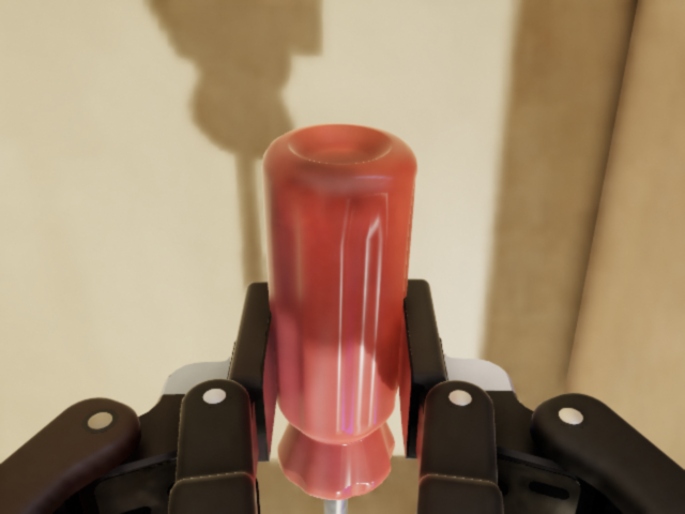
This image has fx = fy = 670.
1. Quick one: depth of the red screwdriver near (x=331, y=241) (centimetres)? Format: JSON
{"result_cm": 12.2}
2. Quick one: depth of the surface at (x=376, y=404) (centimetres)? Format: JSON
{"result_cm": 14.6}
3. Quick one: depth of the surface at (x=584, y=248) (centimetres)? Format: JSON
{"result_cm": 23.6}
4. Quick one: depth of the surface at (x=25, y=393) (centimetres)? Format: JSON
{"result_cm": 26.2}
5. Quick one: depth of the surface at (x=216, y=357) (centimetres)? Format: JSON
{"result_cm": 25.6}
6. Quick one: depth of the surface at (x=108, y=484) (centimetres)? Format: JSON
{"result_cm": 10.9}
